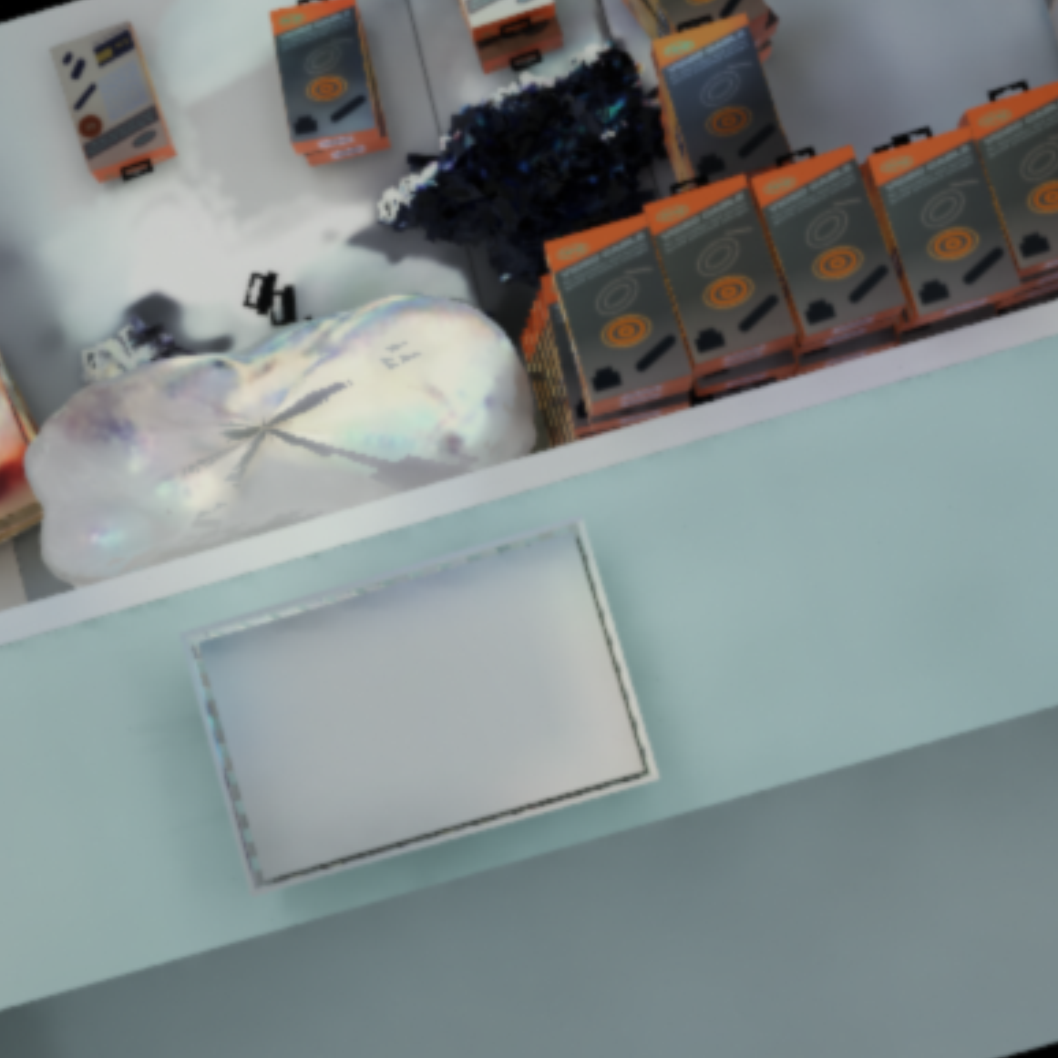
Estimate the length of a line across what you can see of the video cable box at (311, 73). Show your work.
Real size ≈ 10.0 cm
Endpoints: (281, 79), (368, 64)
Apparent size = √((368 − 281)² + (79 − 64)²) = 88 px
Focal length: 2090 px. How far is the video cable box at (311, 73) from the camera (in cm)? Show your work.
Distance = focal length × real size ÷ apparent size = 2090 × 10.0 ÷ 88 = 237.5 cm
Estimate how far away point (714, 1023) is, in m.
2.33
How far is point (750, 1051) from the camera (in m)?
2.33
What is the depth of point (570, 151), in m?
2.40
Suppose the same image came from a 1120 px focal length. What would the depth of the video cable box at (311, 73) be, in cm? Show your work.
Distance = focal length × real size ÷ apparent size = 1120 × 10.0 ÷ 88 = 127.3 cm
